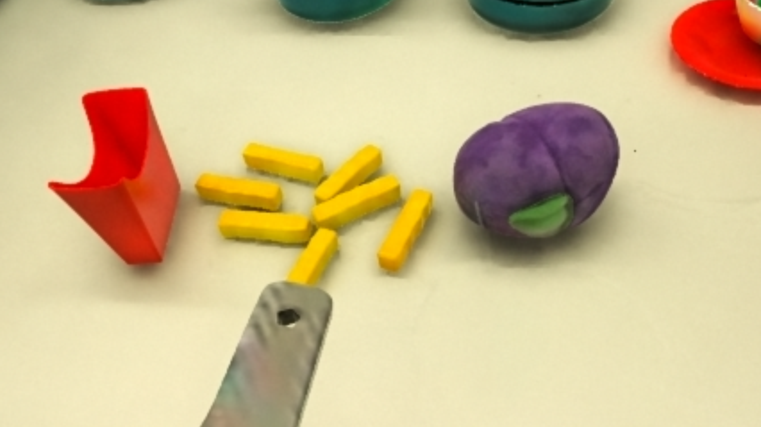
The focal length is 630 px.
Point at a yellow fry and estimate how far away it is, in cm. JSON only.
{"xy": [349, 200], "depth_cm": 35.5}
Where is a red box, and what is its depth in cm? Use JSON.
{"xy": [140, 161], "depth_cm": 37.5}
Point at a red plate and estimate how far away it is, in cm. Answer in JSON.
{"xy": [742, 58], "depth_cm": 40.8}
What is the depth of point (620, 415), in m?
0.281
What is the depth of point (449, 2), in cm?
48.4
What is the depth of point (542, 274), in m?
0.329
